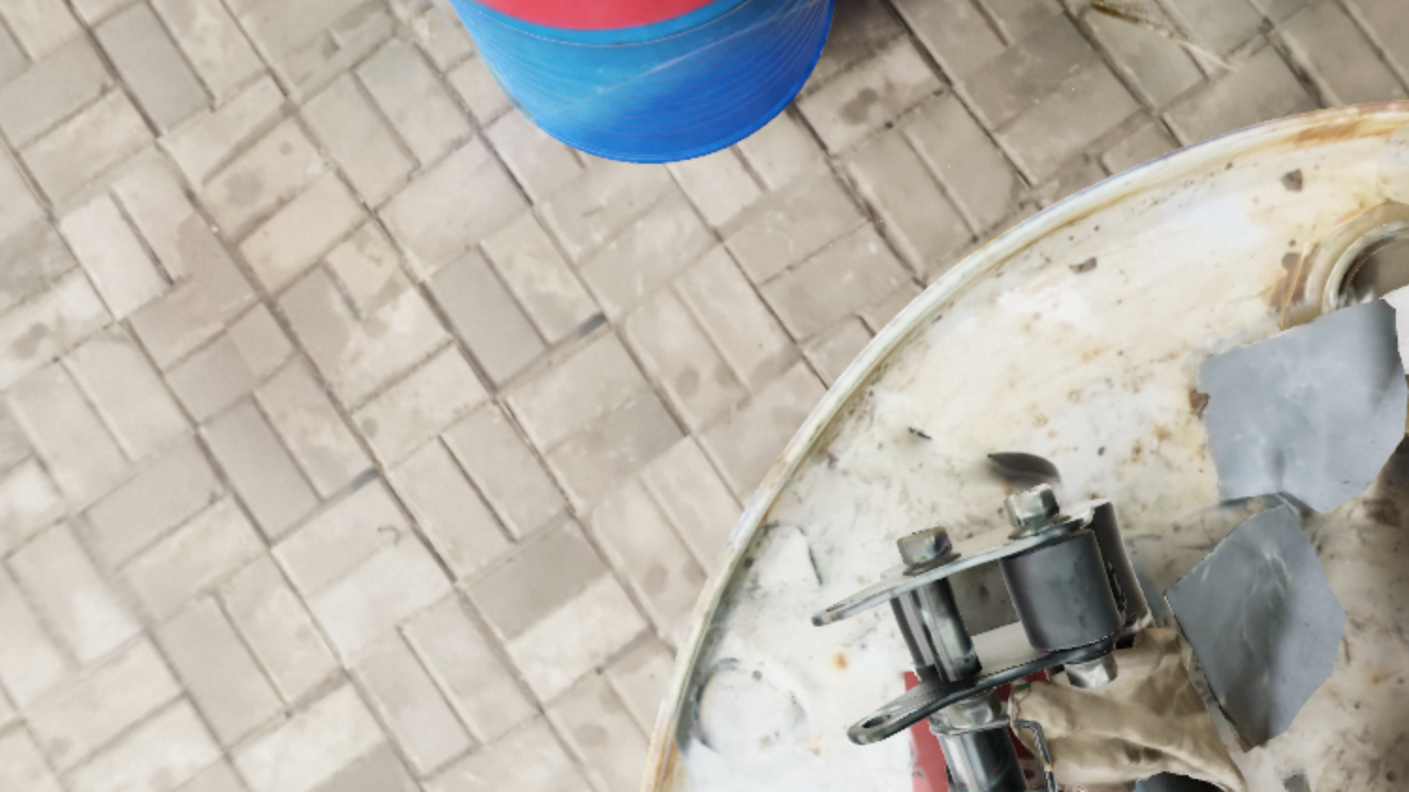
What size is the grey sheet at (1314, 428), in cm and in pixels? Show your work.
Physical size ≈ 6.8 cm
Opposite edges: (1286, 329), (1337, 505)
Apparent size = sqrt((1337 - 1286)^2 + (505 - 329)^2) = 183 px
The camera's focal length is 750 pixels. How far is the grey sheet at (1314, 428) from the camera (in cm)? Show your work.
Distance = focal length * physical size / apparent size = 750 * 6.8 / 183 = 27.9 cm
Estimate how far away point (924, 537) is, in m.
0.222
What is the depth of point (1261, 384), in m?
0.280
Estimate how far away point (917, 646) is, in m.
0.259
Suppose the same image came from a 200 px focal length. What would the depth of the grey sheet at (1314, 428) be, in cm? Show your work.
Distance = focal length * physical size / apparent size = 200 * 6.8 / 183 = 7.4 cm
